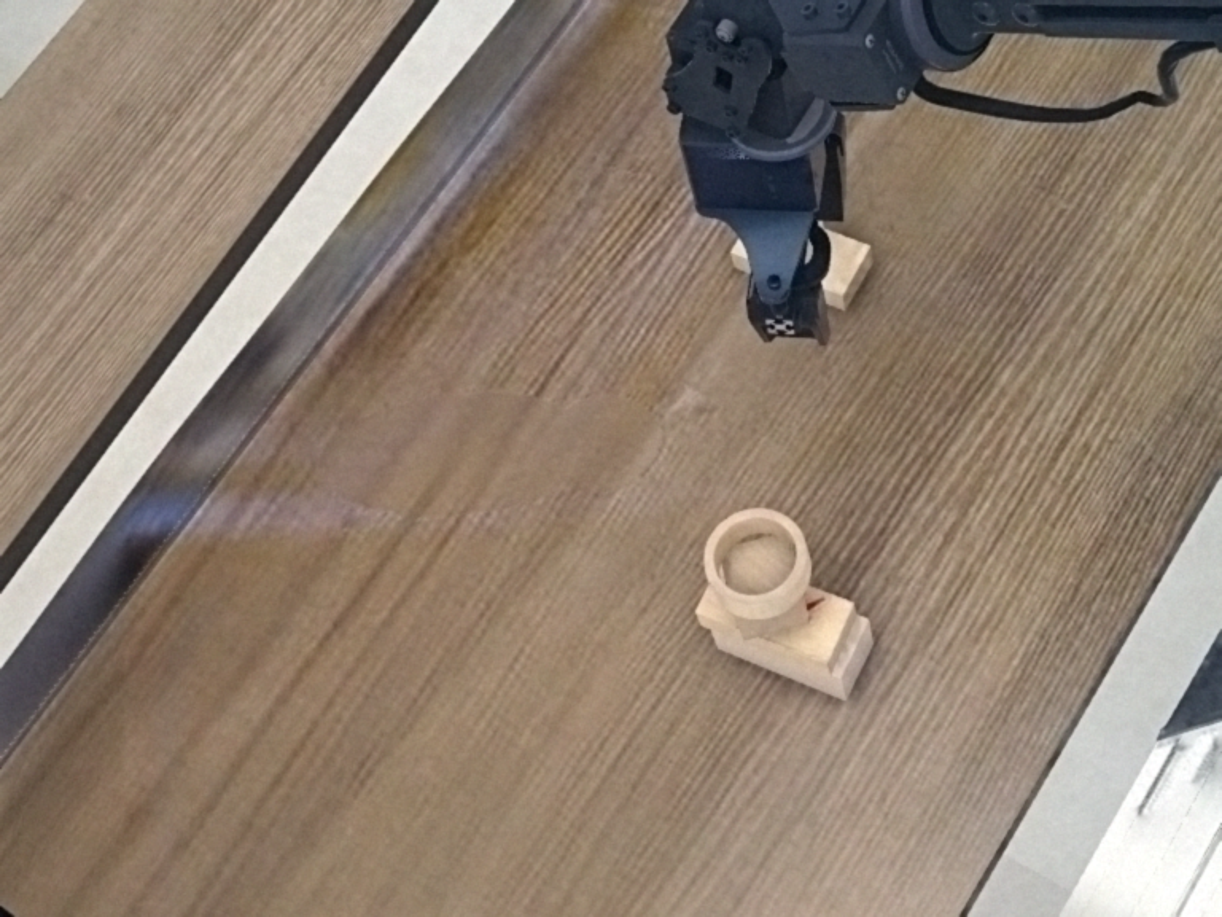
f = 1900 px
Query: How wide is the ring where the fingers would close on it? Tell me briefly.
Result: Something like 1.6 inches.
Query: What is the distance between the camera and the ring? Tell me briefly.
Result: Around 29.2 inches.
